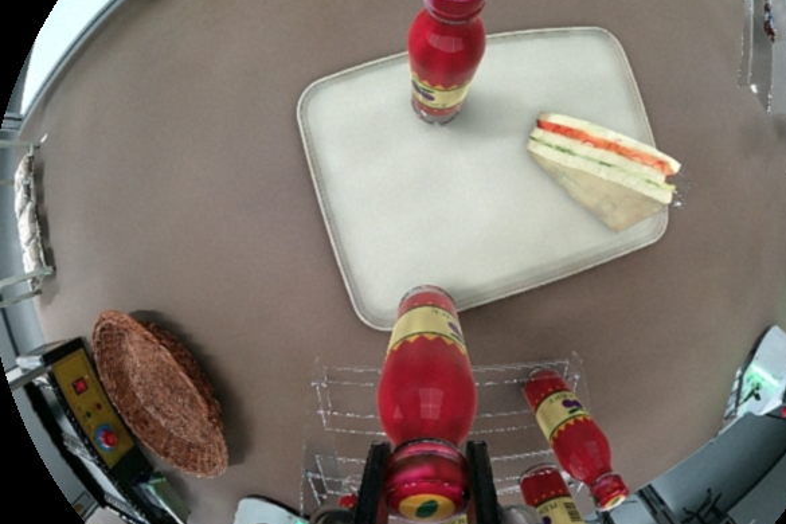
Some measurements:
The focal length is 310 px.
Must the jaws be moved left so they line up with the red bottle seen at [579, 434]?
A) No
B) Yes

A

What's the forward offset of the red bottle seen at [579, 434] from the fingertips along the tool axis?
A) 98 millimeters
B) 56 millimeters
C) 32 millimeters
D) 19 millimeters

A

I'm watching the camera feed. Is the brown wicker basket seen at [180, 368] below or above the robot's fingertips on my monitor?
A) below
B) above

B

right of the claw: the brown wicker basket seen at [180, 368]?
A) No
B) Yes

A

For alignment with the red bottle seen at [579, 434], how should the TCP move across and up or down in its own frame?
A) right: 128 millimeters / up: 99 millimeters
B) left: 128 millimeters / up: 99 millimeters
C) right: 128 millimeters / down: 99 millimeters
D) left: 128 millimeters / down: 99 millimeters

C

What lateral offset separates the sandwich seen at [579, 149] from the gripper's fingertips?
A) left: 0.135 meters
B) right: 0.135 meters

B

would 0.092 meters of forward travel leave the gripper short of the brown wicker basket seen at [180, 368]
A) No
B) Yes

B

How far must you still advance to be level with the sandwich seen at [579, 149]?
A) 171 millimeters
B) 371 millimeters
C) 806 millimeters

A

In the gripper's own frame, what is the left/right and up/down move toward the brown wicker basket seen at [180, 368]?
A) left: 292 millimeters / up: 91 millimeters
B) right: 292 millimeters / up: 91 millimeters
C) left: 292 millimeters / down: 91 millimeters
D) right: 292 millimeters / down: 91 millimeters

C

